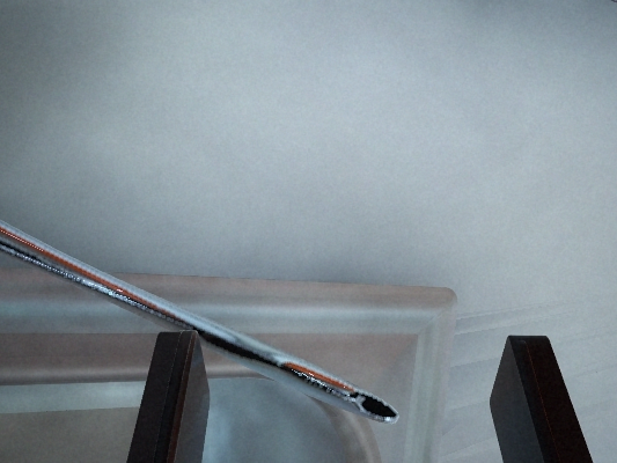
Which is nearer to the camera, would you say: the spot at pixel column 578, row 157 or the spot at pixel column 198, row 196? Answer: spot at pixel column 198, row 196
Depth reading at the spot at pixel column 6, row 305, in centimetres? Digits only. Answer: 17.9
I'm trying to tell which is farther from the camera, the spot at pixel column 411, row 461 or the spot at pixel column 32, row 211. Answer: spot at pixel column 411, row 461
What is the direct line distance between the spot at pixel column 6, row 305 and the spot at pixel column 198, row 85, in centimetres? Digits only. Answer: 8.1
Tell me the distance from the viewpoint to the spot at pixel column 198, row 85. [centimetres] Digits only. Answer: 19.9
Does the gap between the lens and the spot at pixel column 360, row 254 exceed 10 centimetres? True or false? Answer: true
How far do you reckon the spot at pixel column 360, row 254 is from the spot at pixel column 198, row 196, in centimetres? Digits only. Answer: 6.1
